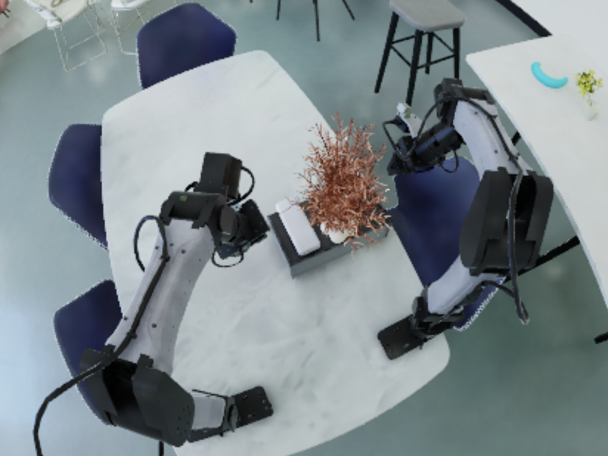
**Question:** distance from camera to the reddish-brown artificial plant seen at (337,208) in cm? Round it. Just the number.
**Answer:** 60

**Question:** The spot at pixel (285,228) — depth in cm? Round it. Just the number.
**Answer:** 77

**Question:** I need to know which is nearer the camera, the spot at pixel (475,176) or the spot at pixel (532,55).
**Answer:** spot at pixel (475,176)

